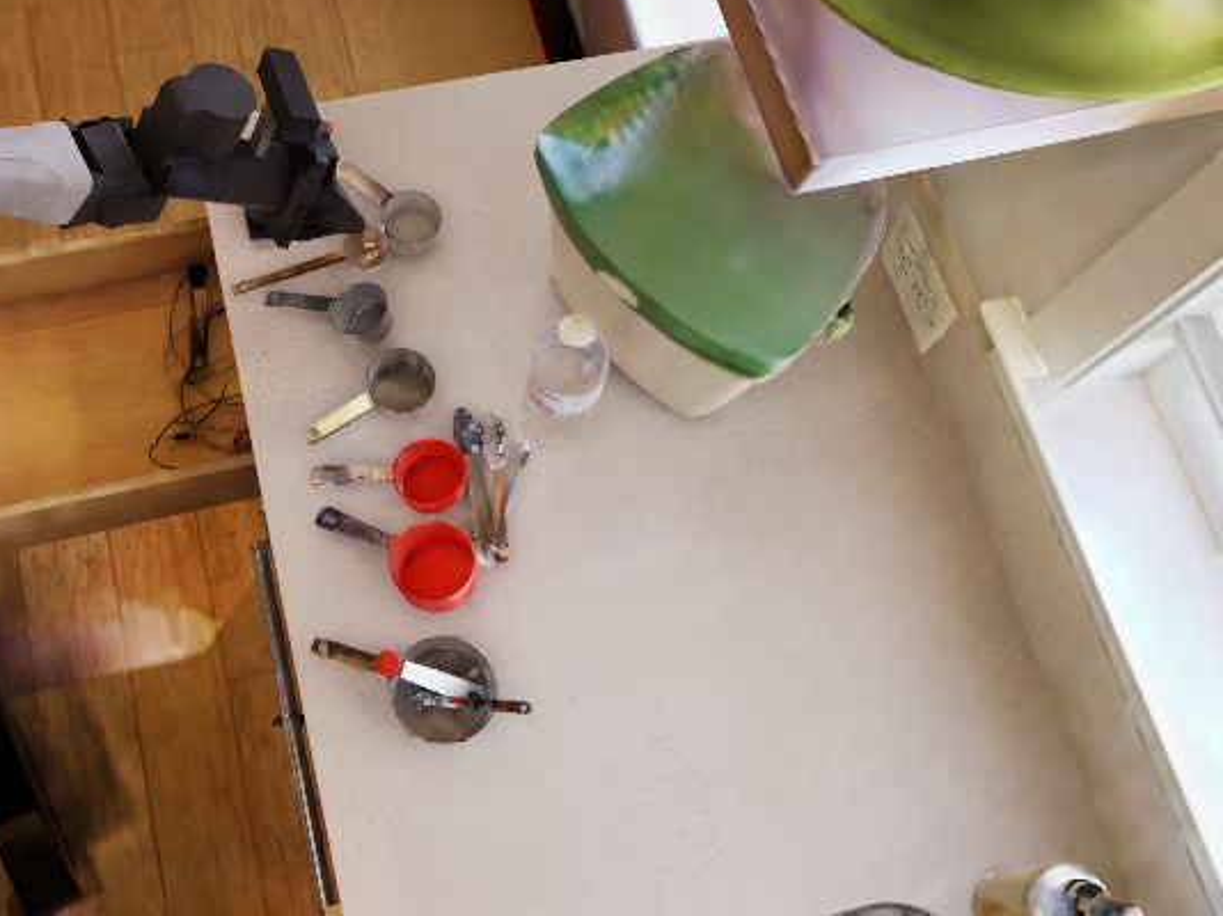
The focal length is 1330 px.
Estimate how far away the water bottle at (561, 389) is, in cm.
109.9
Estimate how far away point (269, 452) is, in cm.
117.2
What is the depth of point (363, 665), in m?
1.068
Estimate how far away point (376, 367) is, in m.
1.191
